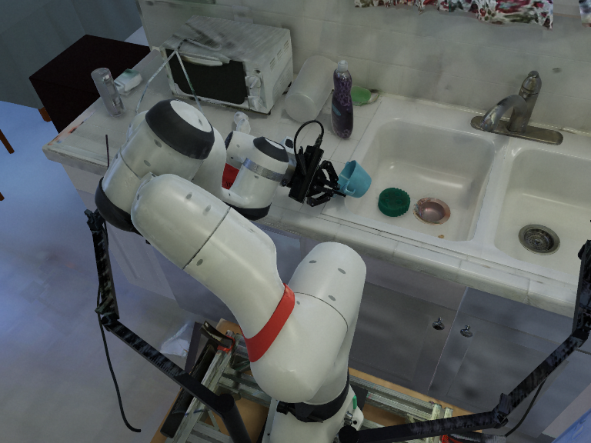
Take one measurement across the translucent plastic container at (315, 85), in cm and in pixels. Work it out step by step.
Real size ~ 23.1 cm
Edges: (293, 119), (328, 58)
Apparent size = sqrt((328 - 293)**2 + (119 - 58)**2) = 70 px
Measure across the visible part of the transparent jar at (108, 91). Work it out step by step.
Real size ~ 16.5 cm
Edges: (98, 68), (120, 116)
Apparent size = sqrt((120 - 98)**2 + (116 - 68)**2) = 53 px
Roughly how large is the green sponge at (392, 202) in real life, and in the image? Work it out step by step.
Real size ~ 10.2 cm
Edges: (378, 202), (410, 202)
Apparent size = 410 - 378 = 32 px
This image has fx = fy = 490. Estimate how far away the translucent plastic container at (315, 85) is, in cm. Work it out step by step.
Distance = focal length * real size / apparent size = 490 * 23.1 / 70 = 161.7 cm
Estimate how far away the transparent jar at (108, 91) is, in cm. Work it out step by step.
Distance = focal length * real size / apparent size = 490 * 16.5 / 53 = 152.5 cm
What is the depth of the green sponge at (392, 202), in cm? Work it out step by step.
Distance = focal length * real size / apparent size = 490 * 10.2 / 32 = 156.2 cm
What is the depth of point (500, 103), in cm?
124.7
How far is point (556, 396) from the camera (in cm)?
142.3
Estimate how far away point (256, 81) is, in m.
1.479
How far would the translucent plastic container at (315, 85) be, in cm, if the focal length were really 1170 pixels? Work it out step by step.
Distance = focal length * real size / apparent size = 1170 * 23.1 / 70 = 386.1 cm
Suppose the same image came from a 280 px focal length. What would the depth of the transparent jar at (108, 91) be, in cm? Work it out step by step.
Distance = focal length * real size / apparent size = 280 * 16.5 / 53 = 87.2 cm
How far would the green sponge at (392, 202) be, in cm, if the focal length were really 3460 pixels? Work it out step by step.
Distance = focal length * real size / apparent size = 3460 * 10.2 / 32 = 1102.9 cm
